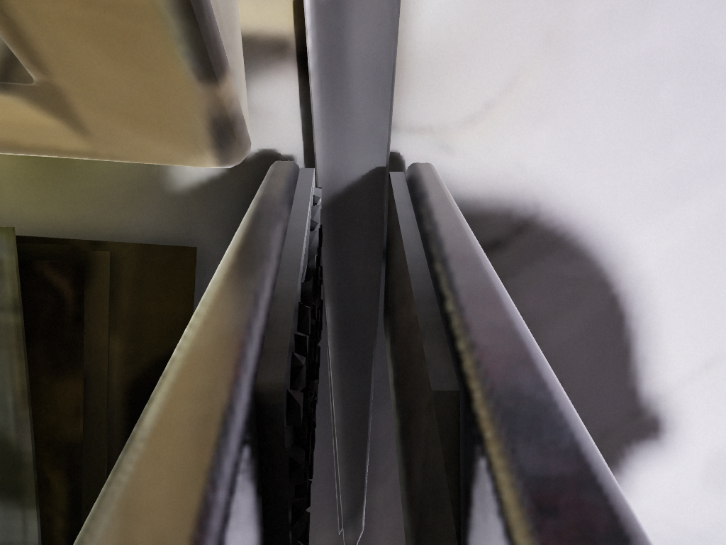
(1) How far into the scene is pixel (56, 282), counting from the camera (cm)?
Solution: 7.3
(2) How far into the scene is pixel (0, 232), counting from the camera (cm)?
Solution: 6.4
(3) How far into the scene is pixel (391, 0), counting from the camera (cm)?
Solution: 9.1
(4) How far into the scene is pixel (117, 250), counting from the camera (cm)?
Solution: 8.9
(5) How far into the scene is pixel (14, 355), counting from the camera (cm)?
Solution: 6.6
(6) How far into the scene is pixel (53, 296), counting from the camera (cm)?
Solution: 7.3
